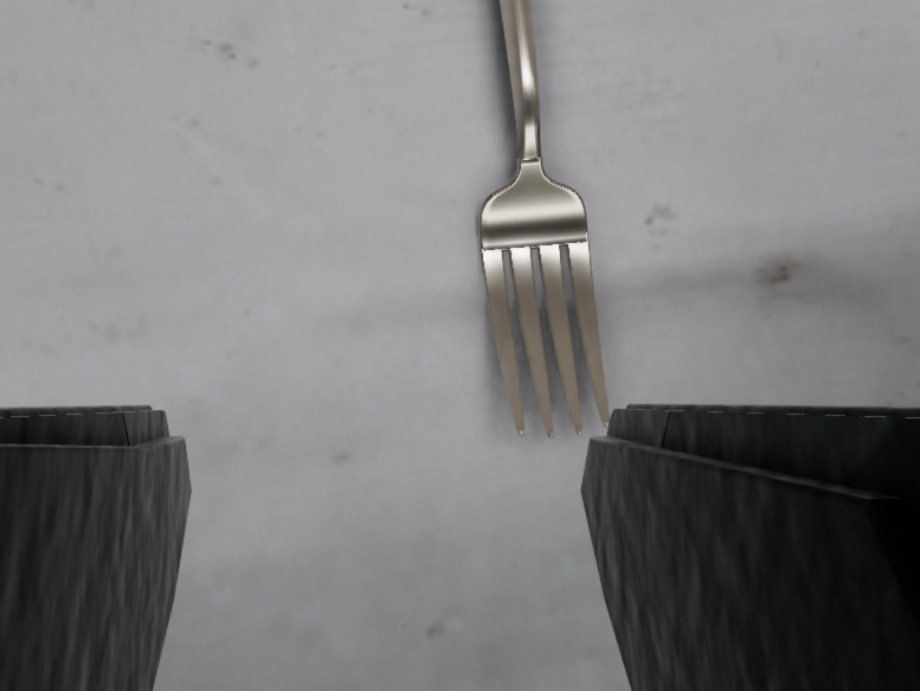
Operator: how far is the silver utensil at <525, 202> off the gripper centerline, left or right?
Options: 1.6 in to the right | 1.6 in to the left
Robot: 1.6 in to the right
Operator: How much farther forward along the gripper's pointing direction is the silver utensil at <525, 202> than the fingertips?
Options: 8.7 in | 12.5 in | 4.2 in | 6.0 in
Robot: 6.0 in
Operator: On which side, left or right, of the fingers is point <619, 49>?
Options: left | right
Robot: right
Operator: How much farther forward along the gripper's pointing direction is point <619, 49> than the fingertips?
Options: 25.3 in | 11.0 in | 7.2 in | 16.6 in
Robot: 7.2 in
